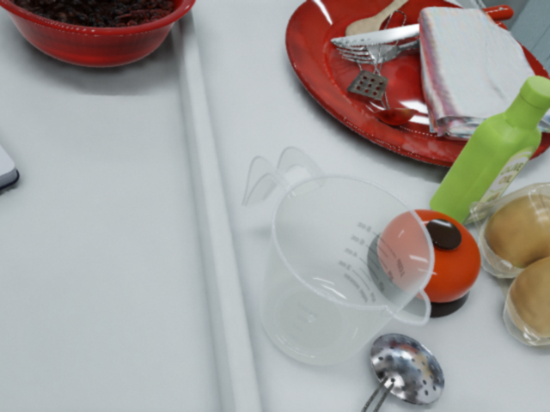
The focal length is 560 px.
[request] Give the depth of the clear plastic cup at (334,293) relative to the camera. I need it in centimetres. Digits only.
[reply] 35.4
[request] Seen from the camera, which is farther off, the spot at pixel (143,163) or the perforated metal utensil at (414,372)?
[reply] spot at pixel (143,163)
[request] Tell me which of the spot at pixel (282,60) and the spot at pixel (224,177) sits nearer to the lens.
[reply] spot at pixel (224,177)
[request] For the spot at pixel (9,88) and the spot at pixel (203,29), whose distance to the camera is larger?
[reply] spot at pixel (203,29)
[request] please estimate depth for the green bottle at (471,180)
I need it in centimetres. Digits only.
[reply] 38.1
